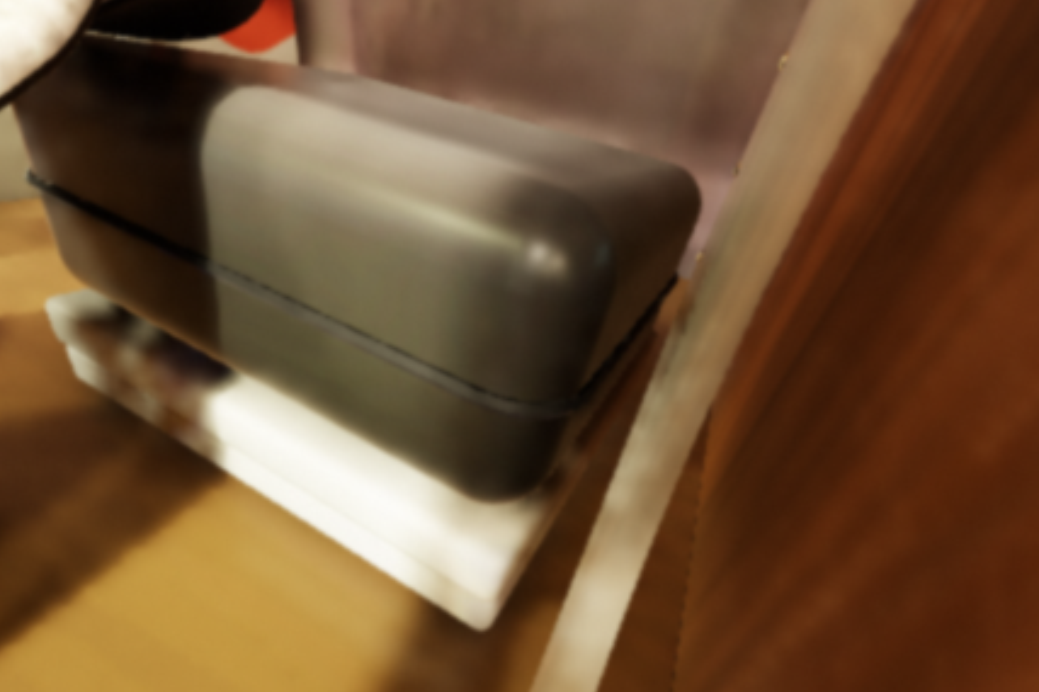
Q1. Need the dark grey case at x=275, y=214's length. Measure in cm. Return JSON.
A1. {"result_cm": 9.8}

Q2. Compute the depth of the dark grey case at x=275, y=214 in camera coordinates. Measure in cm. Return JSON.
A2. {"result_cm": 5.6}

